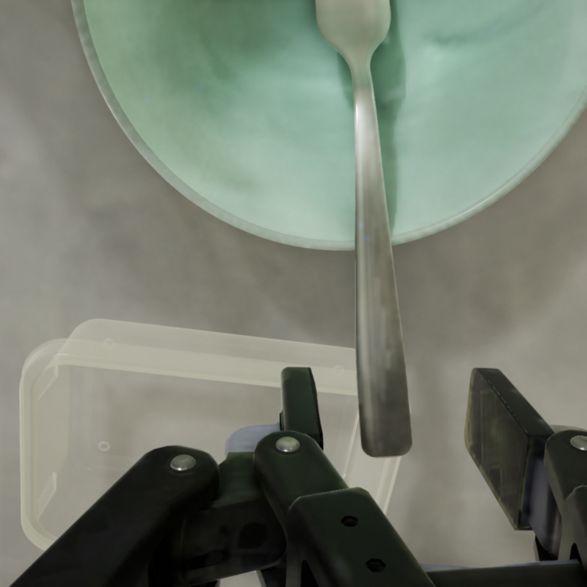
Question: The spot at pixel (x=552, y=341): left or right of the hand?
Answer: right

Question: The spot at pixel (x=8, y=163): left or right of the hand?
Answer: left

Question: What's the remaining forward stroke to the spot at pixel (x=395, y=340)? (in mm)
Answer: approximately 36 mm

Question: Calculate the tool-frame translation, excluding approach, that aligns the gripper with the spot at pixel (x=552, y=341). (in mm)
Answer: 102 mm to the right, 35 mm down

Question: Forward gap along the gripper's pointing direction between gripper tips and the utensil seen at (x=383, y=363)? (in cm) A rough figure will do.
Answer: approximately 3 cm

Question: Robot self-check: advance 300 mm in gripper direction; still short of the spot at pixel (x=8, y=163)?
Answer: no

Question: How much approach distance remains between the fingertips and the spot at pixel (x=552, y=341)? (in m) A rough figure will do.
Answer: approximately 0.13 m

